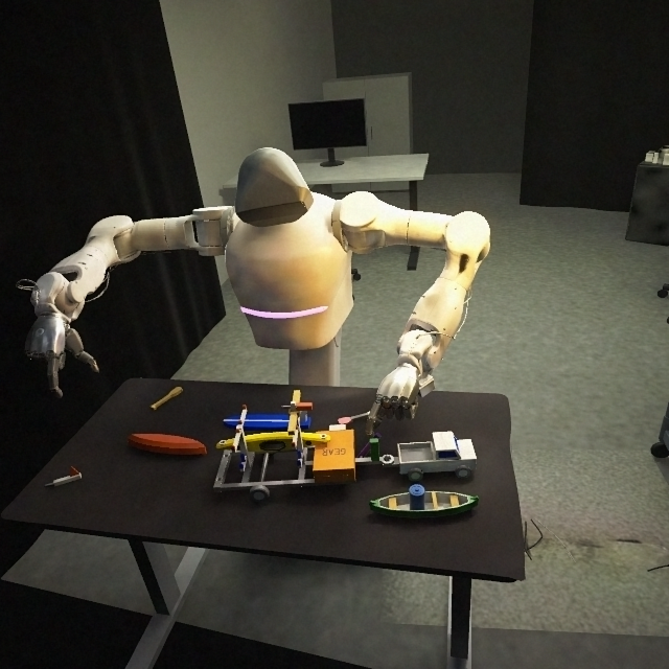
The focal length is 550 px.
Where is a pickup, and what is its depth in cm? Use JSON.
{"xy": [458, 458], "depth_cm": 125.1}
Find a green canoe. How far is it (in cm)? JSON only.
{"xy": [440, 500], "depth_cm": 120.5}
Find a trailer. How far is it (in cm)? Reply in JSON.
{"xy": [328, 460], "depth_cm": 125.2}
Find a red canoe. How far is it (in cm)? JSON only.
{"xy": [144, 439], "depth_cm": 144.1}
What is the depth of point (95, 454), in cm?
146.7
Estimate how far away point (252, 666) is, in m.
1.679
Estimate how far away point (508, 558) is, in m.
1.071
